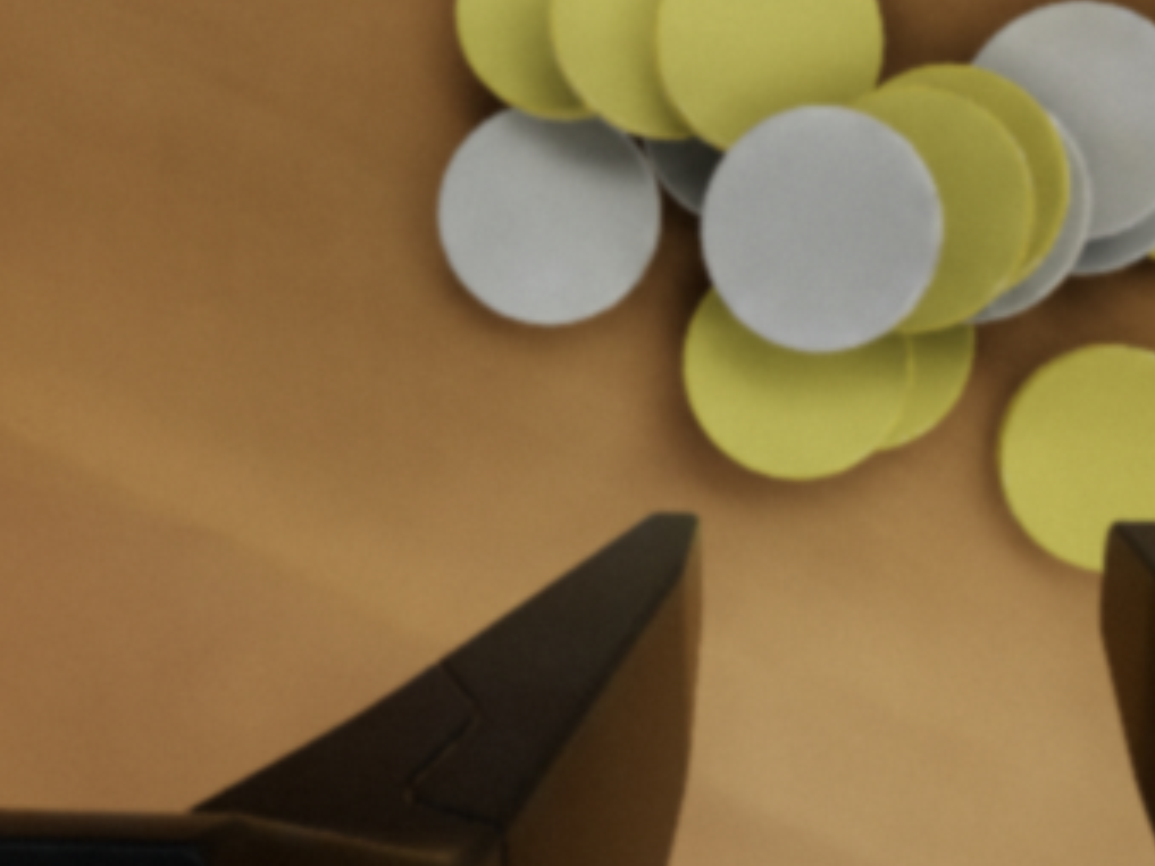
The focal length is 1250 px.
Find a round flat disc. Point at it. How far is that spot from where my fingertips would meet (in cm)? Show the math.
Where the fingertips would meet: at (900, 576), depth: about 10.7 cm
Round flat disc: at (540, 185), depth: about 15.9 cm
Ahead = object depth - fingertip depth = 15.9 - 10.7 = 5.2 cm
Right of the fingertips: about -4.0 cm
Down from the fingertips: about -3.8 cm
Straight-line distance = sqrt(ahead^2 + right^2 + down^2) = sqrt(5.2^2 + (-4.0)^2 + (-3.8)^2) = 7.6 cm
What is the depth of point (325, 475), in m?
0.165
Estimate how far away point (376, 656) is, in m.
0.165
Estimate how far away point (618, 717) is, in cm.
7.5
